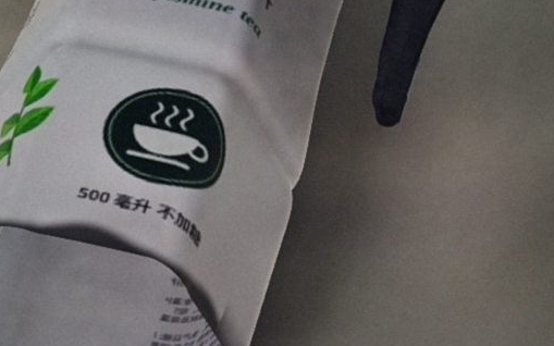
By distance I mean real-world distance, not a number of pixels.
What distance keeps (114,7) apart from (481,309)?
0.338 feet

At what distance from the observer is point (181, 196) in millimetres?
417

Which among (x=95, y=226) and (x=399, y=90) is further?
(x=399, y=90)

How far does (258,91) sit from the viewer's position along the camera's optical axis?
449 millimetres

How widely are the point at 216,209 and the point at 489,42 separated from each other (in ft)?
0.445

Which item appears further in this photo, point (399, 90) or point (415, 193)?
point (415, 193)

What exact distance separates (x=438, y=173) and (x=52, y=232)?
0.127 m

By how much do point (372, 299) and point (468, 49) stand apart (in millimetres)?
83

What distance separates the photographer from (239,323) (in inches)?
16.75

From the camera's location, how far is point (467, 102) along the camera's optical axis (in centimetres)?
52.4

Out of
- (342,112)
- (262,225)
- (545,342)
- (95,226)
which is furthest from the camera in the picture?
(342,112)

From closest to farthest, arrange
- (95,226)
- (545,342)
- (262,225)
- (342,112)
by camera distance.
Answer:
(95,226) → (262,225) → (545,342) → (342,112)

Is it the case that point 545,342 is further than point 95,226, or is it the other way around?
point 545,342

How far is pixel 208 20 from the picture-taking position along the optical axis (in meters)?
0.449

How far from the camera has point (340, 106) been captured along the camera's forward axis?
521 millimetres

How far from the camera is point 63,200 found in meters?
0.412

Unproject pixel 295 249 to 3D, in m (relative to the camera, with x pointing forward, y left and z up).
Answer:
(0.490, -0.004, -0.017)

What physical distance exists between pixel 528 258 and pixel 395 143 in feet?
0.143

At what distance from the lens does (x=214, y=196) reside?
0.425 metres

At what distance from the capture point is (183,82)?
0.435 m

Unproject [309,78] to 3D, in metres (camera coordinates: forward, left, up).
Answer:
(0.476, -0.007, 0.020)

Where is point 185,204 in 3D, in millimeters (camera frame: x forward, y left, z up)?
(416, 17, -6)

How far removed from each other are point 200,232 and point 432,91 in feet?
0.405
